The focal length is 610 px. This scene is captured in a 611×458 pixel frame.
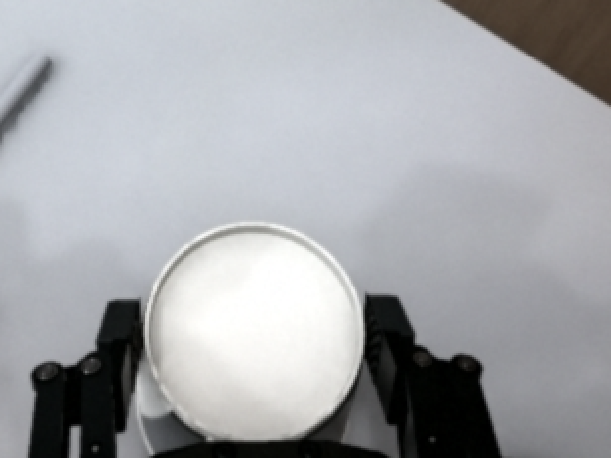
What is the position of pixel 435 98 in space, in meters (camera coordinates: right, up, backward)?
(0.069, 0.071, -0.328)

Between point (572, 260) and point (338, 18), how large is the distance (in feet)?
0.58

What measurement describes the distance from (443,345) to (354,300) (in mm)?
112

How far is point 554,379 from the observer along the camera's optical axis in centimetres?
27.4

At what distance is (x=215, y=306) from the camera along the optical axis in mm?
173

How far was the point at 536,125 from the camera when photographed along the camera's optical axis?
329 millimetres

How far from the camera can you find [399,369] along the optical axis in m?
0.15

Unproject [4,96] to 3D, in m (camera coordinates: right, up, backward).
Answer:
(-0.150, 0.066, -0.283)

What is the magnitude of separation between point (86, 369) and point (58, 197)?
0.16m

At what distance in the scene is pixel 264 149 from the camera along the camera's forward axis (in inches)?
11.85

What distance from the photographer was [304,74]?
0.32m

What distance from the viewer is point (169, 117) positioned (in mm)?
301

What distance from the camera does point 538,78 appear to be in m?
0.34

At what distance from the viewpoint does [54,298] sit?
0.26 m

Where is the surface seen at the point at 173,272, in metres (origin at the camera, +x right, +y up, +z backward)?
(-0.039, -0.012, -0.175)
